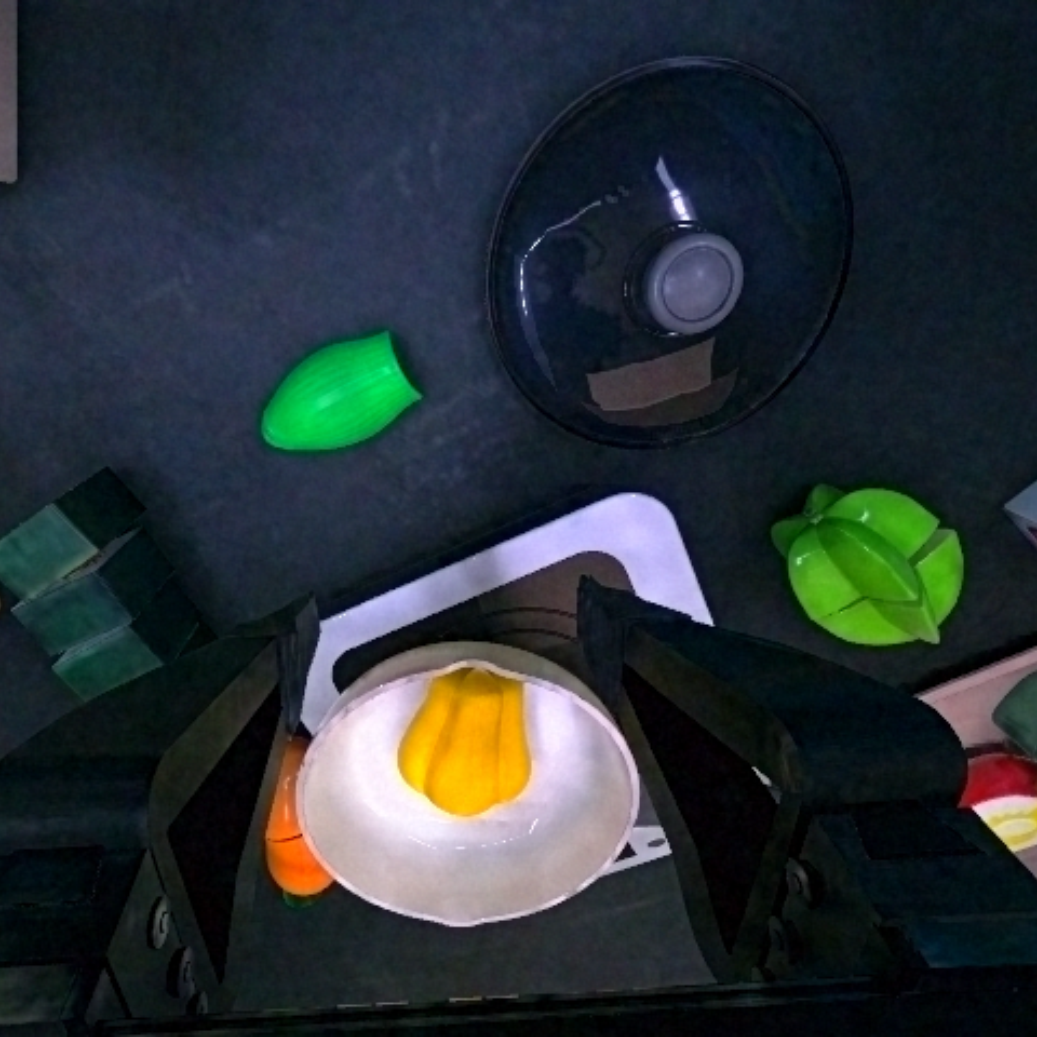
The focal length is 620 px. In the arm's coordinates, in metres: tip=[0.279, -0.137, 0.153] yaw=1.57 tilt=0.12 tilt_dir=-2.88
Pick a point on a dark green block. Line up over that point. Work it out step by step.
Dark green block: at (55, 612)
Where the gripper would land: (444, 474)
Offset right in the image: about -0.134 m
Offset up in the image: about -0.033 m
Image right, in the arm's axes = (cos(yaw), sin(yaw)) = (cos(1.57), sin(1.57)) = (0.001, 1.000)
Image up, in the arm's axes = (-sin(yaw), cos(yaw)) = (-1.000, 0.001)
Move = offset right * image right + offset up * image up = -0.134 * (0.001, 1.000) + (-0.033) * (-1.000, 0.001) = (0.033, -0.134) m
Goal = tip + move = (0.279, -0.137) + (0.033, -0.134) = (0.312, -0.271) m
Length of the move = sqrt(0.033^2 + (-0.134)^2) = 0.138 m
Lined up before moving (within 0.02 m)? 0.138 >= 0.02, so no
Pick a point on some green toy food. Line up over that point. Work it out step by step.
Green toy food: at (854, 534)
Where the gripper would land: (444, 474)
Offset right in the image: about 0.132 m
Offset up in the image: about -0.010 m
Image right, in the arm's axes = (cos(yaw), sin(yaw)) = (cos(1.57), sin(1.57)) = (0.001, 1.000)
Image up, in the arm's axes = (-sin(yaw), cos(yaw)) = (-1.000, 0.001)
Move = offset right * image right + offset up * image up = 0.132 * (0.001, 1.000) + (-0.010) * (-1.000, 0.001) = (0.010, 0.132) m
Goal = tip + move = (0.279, -0.137) + (0.010, 0.132) = (0.289, -0.005) m
Length of the move = sqrt(0.010^2 + 0.132^2) = 0.132 m
Lined up before moving (within 0.02 m)? 0.132 >= 0.02, so no
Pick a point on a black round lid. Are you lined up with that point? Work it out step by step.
Black round lid: at (621, 247)
Where the gripper would land: (444, 474)
Offset right in the image: about 0.055 m
Offset up in the image: about 0.077 m
Image right, in the arm's axes = (cos(yaw), sin(yaw)) = (cos(1.57), sin(1.57)) = (0.001, 1.000)
Image up, in the arm's axes = (-sin(yaw), cos(yaw)) = (-1.000, 0.001)
Move = offset right * image right + offset up * image up = 0.055 * (0.001, 1.000) + 0.077 * (-1.000, 0.001) = (-0.077, 0.055) m
Goal = tip + move = (0.279, -0.137) + (-0.077, 0.055) = (0.202, -0.082) m
Length of the move = sqrt((-0.077)^2 + 0.055^2) = 0.095 m
Lined up (within 0.02 m)? 0.095 >= 0.02, so no
